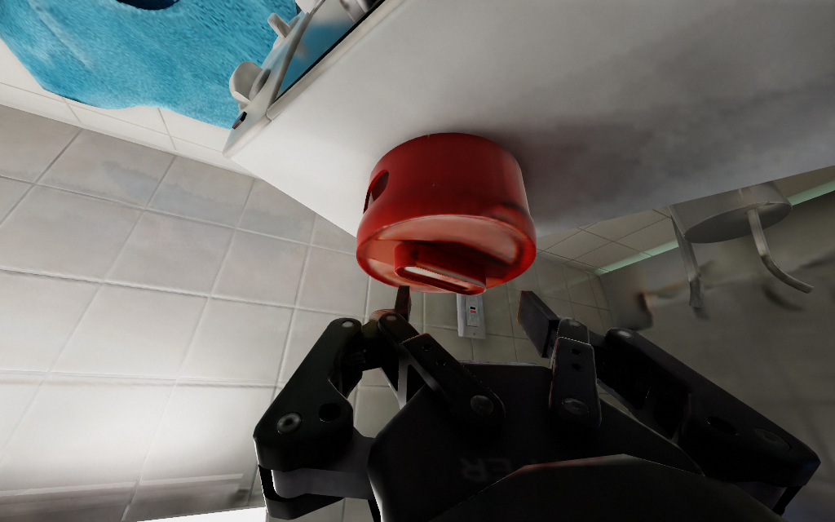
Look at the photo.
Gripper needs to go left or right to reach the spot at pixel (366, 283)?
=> Left.
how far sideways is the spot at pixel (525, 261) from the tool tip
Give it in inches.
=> Right by 1.7 inches.
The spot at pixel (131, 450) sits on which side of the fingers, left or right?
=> Left.
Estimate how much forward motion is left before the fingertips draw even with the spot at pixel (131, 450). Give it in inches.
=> 2.0 inches.
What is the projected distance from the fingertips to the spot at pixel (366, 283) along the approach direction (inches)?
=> 11.2 inches.
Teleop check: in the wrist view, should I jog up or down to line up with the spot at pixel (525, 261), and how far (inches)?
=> Up by 0.8 inches.
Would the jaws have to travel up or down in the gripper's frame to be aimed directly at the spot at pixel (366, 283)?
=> Down.
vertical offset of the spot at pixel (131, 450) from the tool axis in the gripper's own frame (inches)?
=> Down by 8.0 inches.
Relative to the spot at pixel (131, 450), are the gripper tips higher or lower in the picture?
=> Higher.
